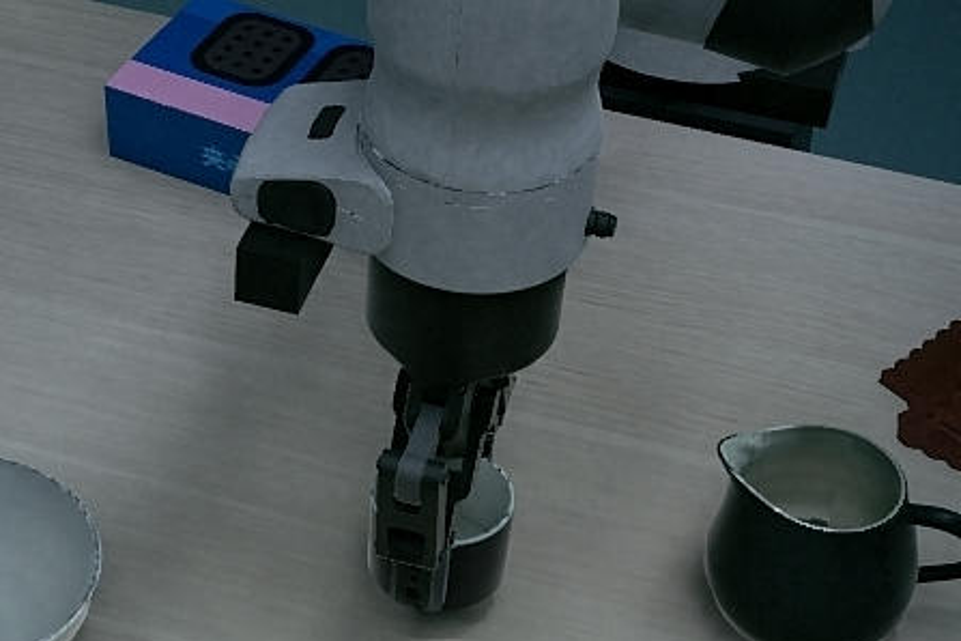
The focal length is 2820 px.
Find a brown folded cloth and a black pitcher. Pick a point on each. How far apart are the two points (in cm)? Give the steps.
Brown folded cloth: pixel (919, 381), depth ≈ 128.9 cm
Black pitcher: pixel (807, 594), depth ≈ 112.3 cm
Offset in the image plane ≈ 12.0 cm
Depth offset = 128.9 - 112.3 = 16.6 cm
Total distance = √(offset in the image plane² + depth offset²) = √(12.0² + 16.6²) = 20.5 cm
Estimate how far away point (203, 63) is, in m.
1.39
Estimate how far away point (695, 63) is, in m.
1.43
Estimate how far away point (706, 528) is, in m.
1.22
